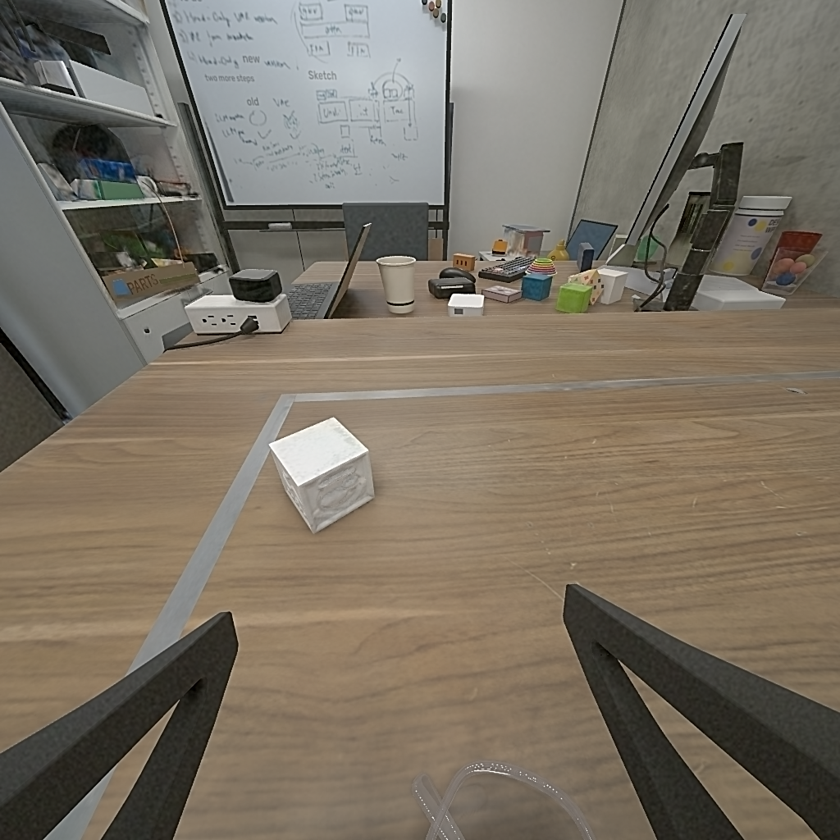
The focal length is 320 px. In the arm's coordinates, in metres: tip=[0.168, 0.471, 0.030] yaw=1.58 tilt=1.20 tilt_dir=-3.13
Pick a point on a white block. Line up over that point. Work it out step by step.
White block: at (326, 455)
Where the gripper would land: (410, 706)
Gap right in the image ≈ -0.052 m
Gap up in the image ≈ 0.127 m
Image right, in the arm's axes = (cos(yaw), sin(yaw)) = (cos(1.58), sin(1.58)) = (-0.009, 1.000)
Image up, in the arm's axes = (-sin(yaw), cos(yaw)) = (-1.000, -0.009)
Move = gap right * image right + gap up * image up = -0.052 * (-0.009, 1.000) + 0.127 * (-1.000, -0.009) = (-0.127, -0.053) m
New position = tip + move = (0.168, 0.471) + (-0.127, -0.053) = (0.041, 0.418) m
Length of the move = sqrt((-0.127)^2 + (-0.053)^2) = 0.138 m
Lined up to begin with (within 0.02 m)? 0.138 >= 0.02, so no
